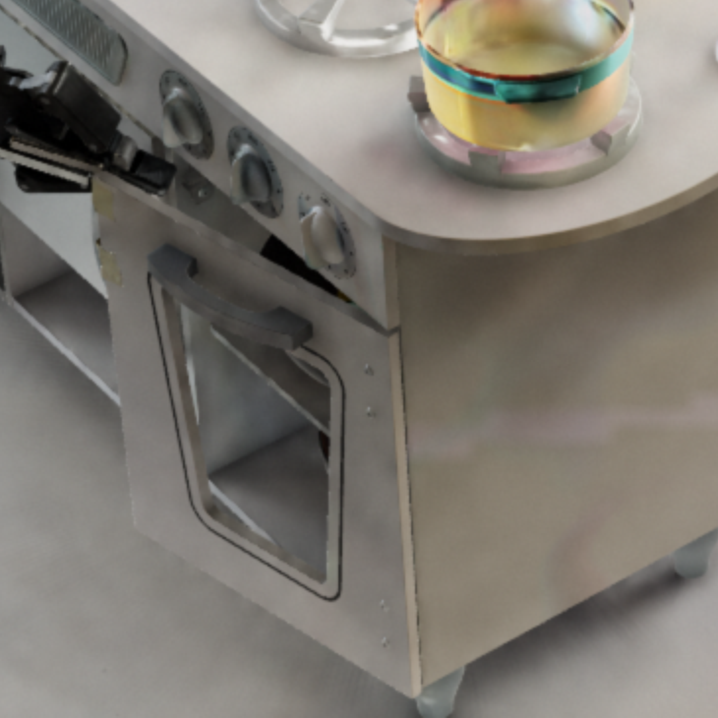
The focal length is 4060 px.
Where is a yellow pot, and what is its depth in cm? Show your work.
Position in the image: (502, 44)
Opposite edges: (419, 49), (631, 49)
Span in the image = 631 - 419 = 212 px
Physical span ≈ 12.0 cm
Distance from the camera = focal length * physical span / span in the image = 4060 * 12.0 / 212 = 229.8 cm
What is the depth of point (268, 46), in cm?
245.2
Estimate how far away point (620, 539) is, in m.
2.604
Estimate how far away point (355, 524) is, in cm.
249.5
